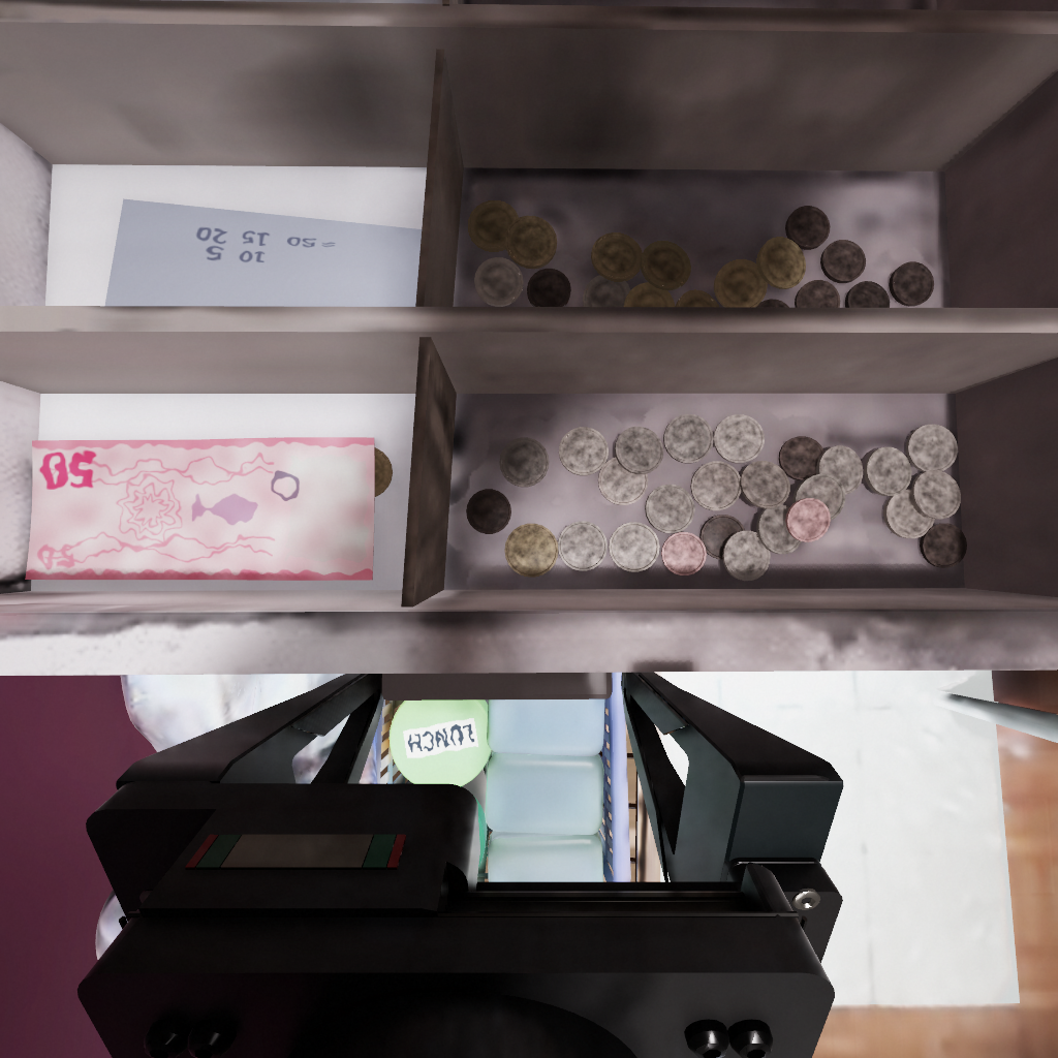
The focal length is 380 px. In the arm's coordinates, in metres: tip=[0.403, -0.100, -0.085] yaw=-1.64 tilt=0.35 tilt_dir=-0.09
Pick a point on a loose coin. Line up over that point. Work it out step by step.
Loose coin: at (735, 434)
Spot straight below the gripper: (505, 674)
Gap right in the picture ≈ 0.108 m
Gap up in the picture ≈ 0.107 m
Picture right, in the arm's axes = (cos(yaw), sin(yaw)) = (cos(-1.64), sin(-1.64)) = (-0.069, -0.998)
Picture up, in the arm's axes = (-sin(yaw), cos(yaw)) = (0.998, -0.069)
Move = gap right * picture right + gap up * picture up = 0.108 * (-0.069, -0.998) + 0.107 * (0.998, -0.069) = (0.099, -0.115) m
Target = tip + move = (0.403, -0.100) + (0.099, -0.115) = (0.502, -0.215) m
Length of the move = sqrt(0.099^2 + (-0.115)^2) = 0.152 m
Lined up before moving (within 0.02 m)? 0.152 >= 0.02, so no
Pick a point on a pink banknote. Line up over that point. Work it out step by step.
Pink banknote: at (147, 517)
Spot straight below the gripper: (505, 674)
Gap right in the picture ≈ -0.165 m
Gap up in the picture ≈ 0.066 m
Picture right, in the arm's axes = (cos(yaw), sin(yaw)) = (cos(-1.64), sin(-1.64)) = (-0.069, -0.998)
Picture up, in the arm's axes = (-sin(yaw), cos(yaw)) = (0.998, -0.069)
Move = gap right * picture right + gap up * picture up = -0.165 * (-0.069, -0.998) + 0.066 * (0.998, -0.069) = (0.077, 0.160) m
Target = tip + move = (0.403, -0.100) + (0.077, 0.160) = (0.480, 0.060) m
Length of the move = sqrt(0.077^2 + 0.160^2) = 0.178 m
Lined up before moving (within 0.02 m)? 0.178 >= 0.02, so no
